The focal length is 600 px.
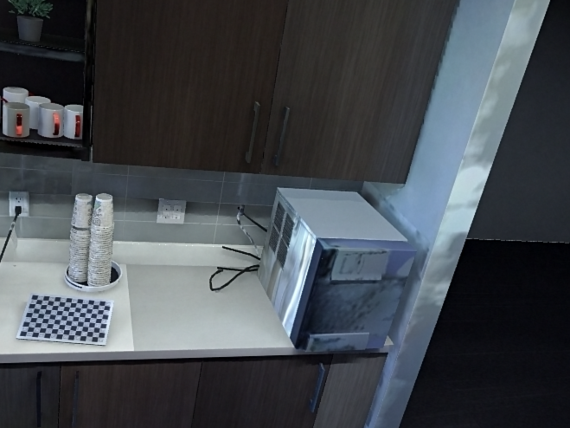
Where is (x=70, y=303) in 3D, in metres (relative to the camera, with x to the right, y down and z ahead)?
(-0.788, 0.329, 2.182)

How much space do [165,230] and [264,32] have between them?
3.351ft

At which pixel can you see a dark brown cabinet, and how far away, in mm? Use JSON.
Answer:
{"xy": [368, 112], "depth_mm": 2228}

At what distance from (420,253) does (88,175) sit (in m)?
1.349

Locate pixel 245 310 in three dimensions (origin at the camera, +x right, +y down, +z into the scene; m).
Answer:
(-0.164, 0.398, 2.462)

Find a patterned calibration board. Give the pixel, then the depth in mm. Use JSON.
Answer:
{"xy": [39, 315], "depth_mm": 2117}

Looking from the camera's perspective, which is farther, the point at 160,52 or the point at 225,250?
the point at 225,250

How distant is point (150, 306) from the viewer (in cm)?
236.2

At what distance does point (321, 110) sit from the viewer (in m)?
2.170

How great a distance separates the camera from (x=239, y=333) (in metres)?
2.312

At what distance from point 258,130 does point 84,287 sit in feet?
3.059

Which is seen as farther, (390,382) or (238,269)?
(238,269)

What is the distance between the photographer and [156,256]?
2.631 m

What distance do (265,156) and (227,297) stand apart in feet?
2.221

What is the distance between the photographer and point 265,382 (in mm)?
2374

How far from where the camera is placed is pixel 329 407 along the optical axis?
2.541 m

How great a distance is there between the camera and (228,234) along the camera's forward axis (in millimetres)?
2698

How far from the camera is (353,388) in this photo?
8.297ft

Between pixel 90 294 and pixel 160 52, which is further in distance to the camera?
pixel 90 294
